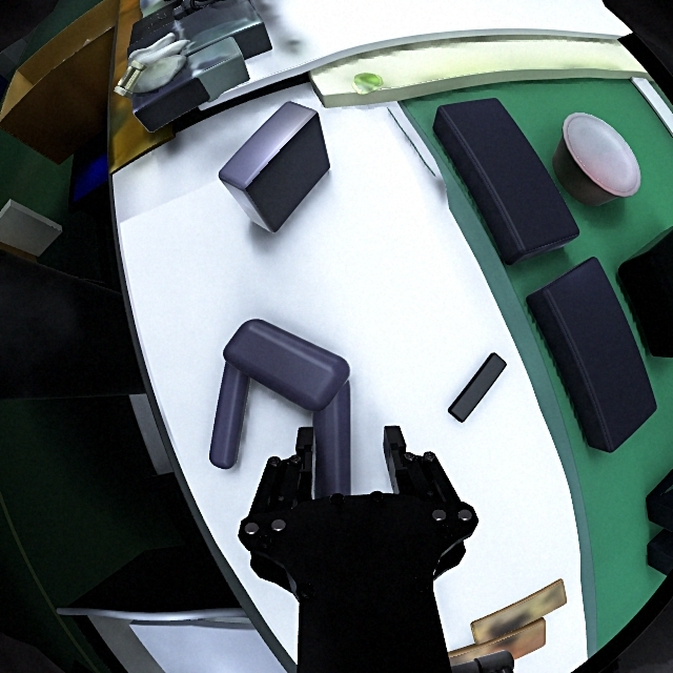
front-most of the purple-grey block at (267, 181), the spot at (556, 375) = purple-grey block at (267, 181)
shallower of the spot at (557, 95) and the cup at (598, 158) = cup at (598, 158)
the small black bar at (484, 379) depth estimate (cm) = 21.4
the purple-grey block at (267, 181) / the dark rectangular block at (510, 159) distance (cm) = 17.8
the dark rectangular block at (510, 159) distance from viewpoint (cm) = 20.7
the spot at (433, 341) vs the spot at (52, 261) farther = spot at (52, 261)
